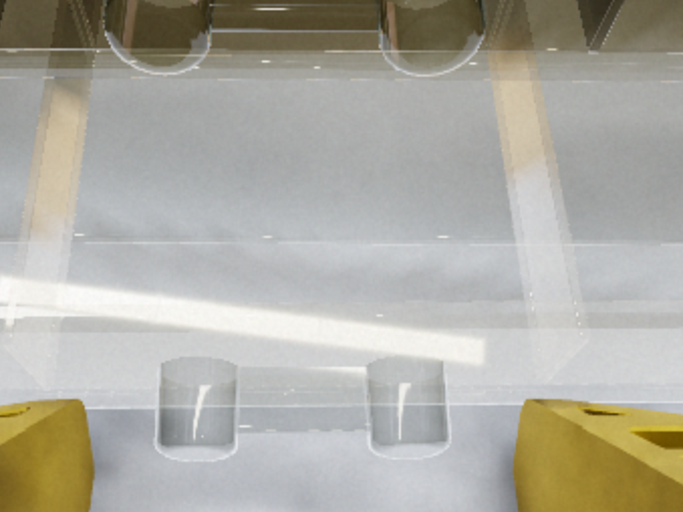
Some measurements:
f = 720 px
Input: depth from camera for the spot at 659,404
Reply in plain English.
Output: Along the camera's viewing axis, the spot at 659,404 is 4 inches out.
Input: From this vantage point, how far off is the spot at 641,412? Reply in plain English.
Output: The estimated depth of the spot at 641,412 from the camera is 3 inches.
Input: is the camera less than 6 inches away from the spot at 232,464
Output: Yes.
